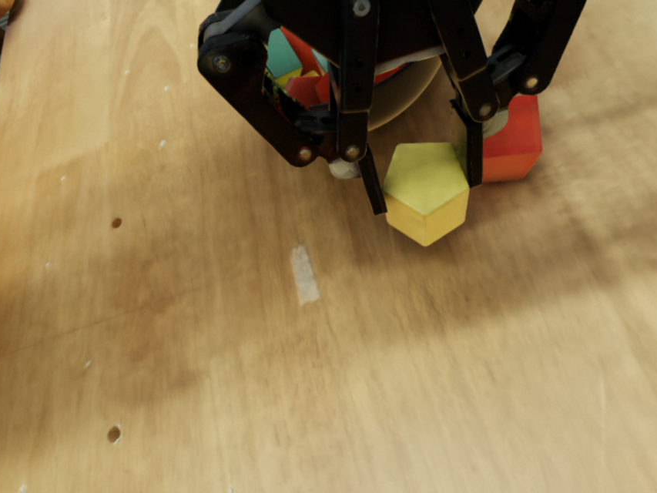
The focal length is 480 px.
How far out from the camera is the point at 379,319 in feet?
0.920

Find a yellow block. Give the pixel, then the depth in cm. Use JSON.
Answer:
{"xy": [425, 189], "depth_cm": 21.8}

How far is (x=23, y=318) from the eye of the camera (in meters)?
0.366

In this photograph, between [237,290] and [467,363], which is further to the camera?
[237,290]

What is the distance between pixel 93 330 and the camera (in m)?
0.341

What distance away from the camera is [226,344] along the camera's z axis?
11.97 inches

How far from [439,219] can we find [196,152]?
0.763ft

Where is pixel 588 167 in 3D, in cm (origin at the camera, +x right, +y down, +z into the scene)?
(15.4, -4.7, 28.0)

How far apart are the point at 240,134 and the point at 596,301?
27.3 centimetres

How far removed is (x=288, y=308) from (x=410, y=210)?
11.7 cm

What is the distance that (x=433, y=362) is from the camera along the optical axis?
26.1cm

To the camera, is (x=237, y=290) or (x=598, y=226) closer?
(x=598, y=226)

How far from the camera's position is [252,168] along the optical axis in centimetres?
35.9

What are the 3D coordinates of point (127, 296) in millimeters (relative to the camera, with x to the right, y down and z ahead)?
(-145, 36, 344)

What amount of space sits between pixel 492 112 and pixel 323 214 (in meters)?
0.155

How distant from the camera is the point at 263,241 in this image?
1.077 ft

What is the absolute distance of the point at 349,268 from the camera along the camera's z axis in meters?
0.300
